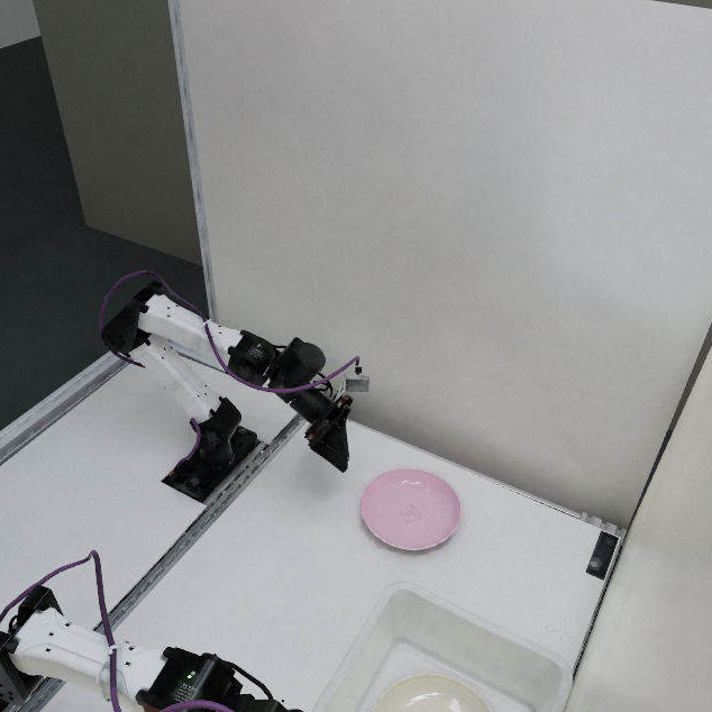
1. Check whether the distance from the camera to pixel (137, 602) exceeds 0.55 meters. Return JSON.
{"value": true}
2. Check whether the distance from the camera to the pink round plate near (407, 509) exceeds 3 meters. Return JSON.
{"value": false}
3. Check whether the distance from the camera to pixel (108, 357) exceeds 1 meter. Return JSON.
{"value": true}
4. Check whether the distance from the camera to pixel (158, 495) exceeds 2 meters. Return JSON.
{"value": false}
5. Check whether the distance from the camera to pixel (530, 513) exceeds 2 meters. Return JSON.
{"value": false}
